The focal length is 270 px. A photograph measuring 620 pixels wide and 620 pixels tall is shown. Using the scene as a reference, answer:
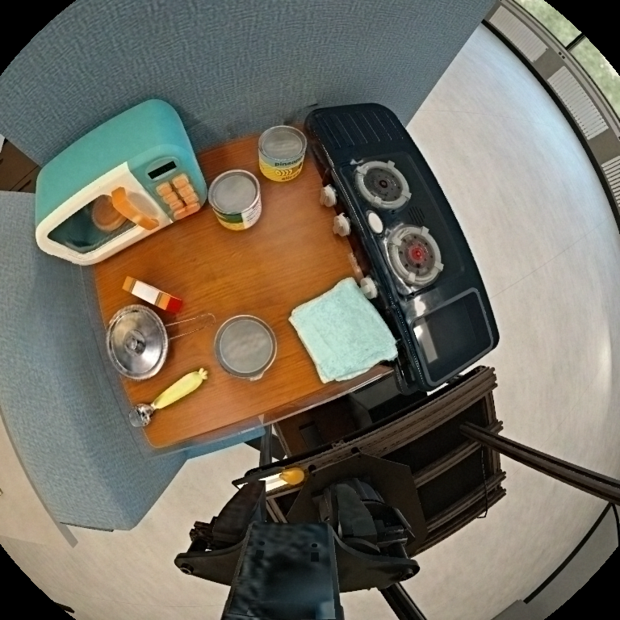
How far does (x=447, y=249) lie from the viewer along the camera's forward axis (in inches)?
13.93

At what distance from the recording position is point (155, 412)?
320 millimetres

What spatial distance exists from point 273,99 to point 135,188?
0.244 m

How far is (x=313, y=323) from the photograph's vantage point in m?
0.351

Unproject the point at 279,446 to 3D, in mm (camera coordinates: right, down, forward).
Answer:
(-120, 545, 966)

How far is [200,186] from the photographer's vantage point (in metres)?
0.292

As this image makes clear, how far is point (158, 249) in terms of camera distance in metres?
0.338

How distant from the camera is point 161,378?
326mm

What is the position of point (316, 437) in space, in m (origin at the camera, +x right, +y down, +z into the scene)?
(0.020, 0.424, 0.819)

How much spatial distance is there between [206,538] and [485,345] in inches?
16.95

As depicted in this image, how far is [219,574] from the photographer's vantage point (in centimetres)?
6.7

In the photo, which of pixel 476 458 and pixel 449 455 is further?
pixel 476 458

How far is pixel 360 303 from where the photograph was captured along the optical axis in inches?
13.88

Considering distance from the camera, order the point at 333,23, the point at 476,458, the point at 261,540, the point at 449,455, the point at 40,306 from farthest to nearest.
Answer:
the point at 476,458 → the point at 449,455 → the point at 40,306 → the point at 333,23 → the point at 261,540

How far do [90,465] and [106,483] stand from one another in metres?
0.035

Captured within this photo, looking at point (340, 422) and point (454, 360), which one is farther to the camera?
point (340, 422)

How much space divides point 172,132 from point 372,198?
0.263m
